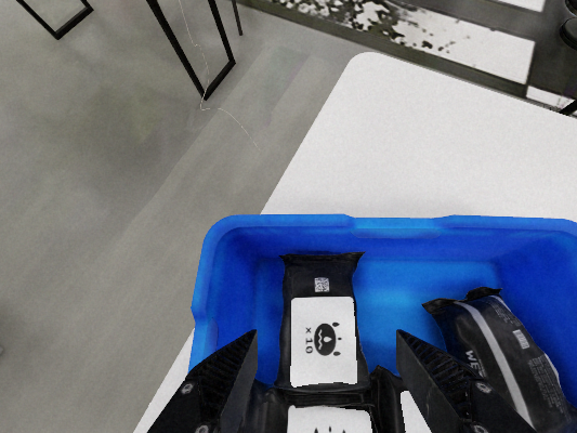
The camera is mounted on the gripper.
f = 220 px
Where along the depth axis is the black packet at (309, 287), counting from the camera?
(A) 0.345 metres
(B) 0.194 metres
(B)

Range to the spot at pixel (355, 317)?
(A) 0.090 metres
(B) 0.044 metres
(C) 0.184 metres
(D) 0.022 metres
(C)

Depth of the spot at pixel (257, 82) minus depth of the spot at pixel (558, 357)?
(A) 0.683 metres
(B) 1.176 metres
(B)

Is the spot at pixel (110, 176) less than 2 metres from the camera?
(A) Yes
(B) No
(A)

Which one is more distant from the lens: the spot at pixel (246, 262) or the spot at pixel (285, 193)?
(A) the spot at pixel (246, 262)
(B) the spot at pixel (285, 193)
(B)

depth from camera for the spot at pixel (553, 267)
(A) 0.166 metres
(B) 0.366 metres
(A)

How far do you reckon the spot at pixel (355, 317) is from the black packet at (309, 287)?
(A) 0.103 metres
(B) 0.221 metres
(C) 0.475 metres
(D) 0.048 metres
(D)

